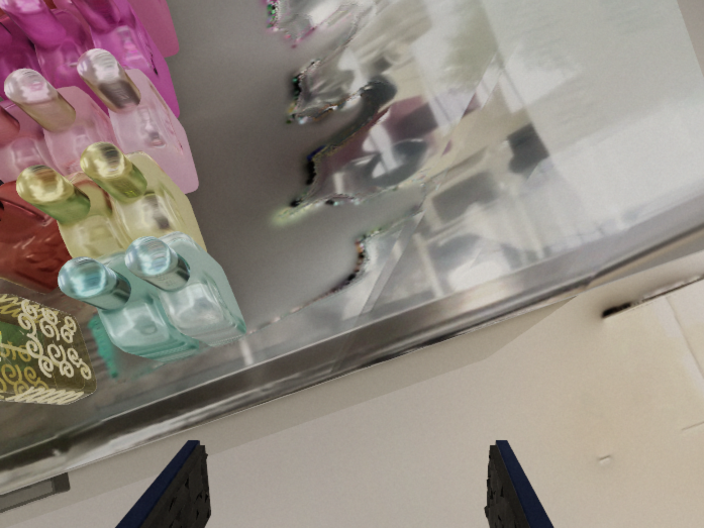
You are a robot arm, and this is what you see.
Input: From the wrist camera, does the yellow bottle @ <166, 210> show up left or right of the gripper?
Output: left
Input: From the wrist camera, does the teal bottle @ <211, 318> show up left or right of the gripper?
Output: left
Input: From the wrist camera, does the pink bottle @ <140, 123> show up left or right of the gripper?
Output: left
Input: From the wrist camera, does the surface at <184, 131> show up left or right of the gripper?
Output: left
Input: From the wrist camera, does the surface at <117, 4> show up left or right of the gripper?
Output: left
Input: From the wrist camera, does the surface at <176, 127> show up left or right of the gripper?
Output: left
